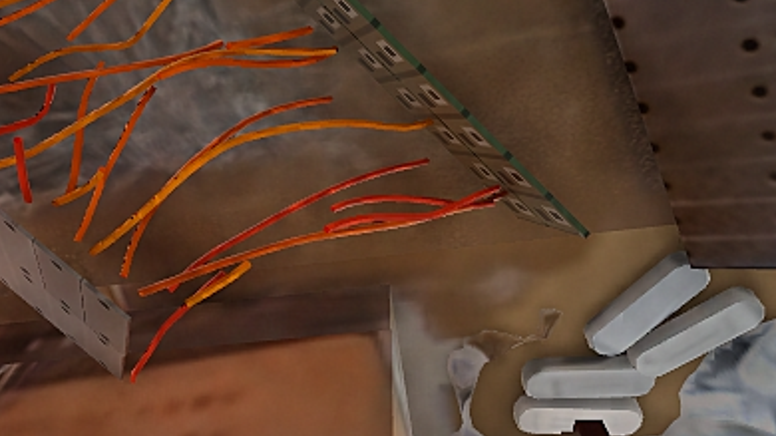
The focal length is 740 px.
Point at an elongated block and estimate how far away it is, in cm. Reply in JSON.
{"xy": [675, 273], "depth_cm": 29.9}
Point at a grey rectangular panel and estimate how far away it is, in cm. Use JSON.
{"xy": [112, 323], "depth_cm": 20.0}
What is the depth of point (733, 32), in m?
0.224
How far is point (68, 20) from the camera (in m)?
0.275
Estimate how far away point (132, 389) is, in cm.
26.3
